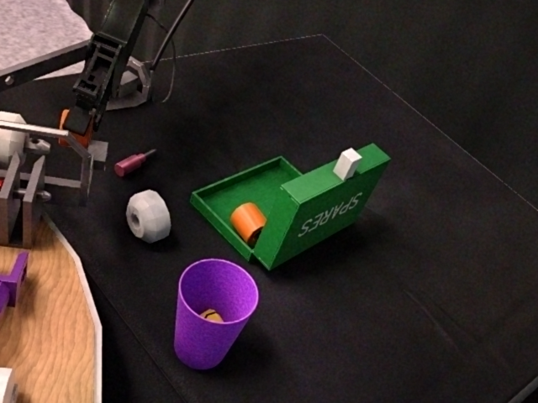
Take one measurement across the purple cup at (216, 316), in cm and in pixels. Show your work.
Real span ≈ 9.1 cm
Edge pixels: (212, 367), (221, 260)
Span in pixels = √((221 - 212)² + (367 - 260)²) = 107 px
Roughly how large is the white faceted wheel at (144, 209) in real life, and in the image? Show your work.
Real span ≈ 4.9 cm
Edge pixels: (138, 193), (157, 240)
Span in pixels = √((157 - 138)² + (240 - 193)²) = 51 px
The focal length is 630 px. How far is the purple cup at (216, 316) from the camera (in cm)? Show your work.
Depth = focal length · real span / span in pixels = 630 · 9.1 / 107 = 53.6 cm
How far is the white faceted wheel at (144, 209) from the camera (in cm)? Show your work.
Depth = focal length · real span / span in pixels = 630 · 4.9 / 51 = 60.5 cm
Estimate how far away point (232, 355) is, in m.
0.548
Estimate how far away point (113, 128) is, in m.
0.726
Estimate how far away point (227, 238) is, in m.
0.640
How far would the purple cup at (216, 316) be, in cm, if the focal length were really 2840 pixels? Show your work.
Depth = focal length · real span / span in pixels = 2840 · 9.1 / 107 = 241.5 cm
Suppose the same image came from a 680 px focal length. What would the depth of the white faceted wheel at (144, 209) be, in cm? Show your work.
Depth = focal length · real span / span in pixels = 680 · 4.9 / 51 = 65.3 cm
